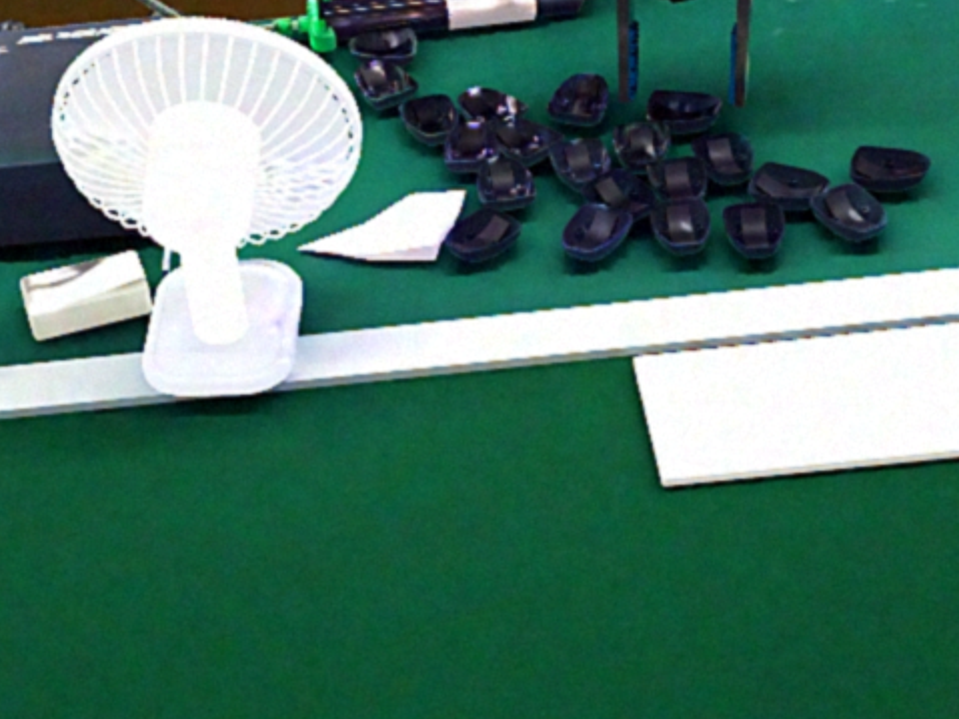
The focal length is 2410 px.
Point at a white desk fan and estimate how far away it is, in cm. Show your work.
Pixel: (229, 161)
Opposite edges: (140, 230), (360, 145)
Size in the image = √((360 − 140)² + (230 − 145)²) = 236 px
Real size ≈ 13.9 cm
Distance from the camera = focal length × real size / size in the image = 2410 × 13.9 / 236 = 141.9 cm
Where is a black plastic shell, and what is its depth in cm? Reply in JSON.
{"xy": [765, 185], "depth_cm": 143.8}
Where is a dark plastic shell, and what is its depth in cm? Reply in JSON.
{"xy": [669, 109], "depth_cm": 151.8}
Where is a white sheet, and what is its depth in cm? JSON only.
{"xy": [415, 219], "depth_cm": 144.8}
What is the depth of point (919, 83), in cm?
151.6
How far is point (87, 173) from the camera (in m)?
1.361
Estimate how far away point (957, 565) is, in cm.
119.9
